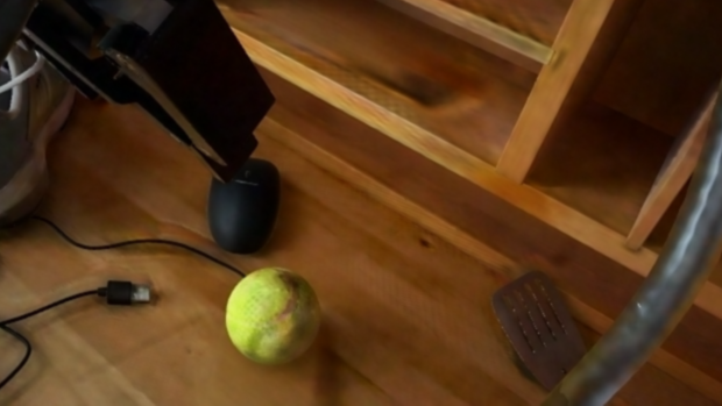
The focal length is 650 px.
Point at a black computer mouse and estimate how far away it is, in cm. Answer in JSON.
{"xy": [250, 213], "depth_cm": 51.2}
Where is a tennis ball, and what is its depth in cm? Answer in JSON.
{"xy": [287, 322], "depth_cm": 40.7}
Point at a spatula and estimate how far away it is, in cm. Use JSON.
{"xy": [554, 363], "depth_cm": 46.9}
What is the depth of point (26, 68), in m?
0.52
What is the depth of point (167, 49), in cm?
16.3
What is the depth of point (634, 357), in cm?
16.6
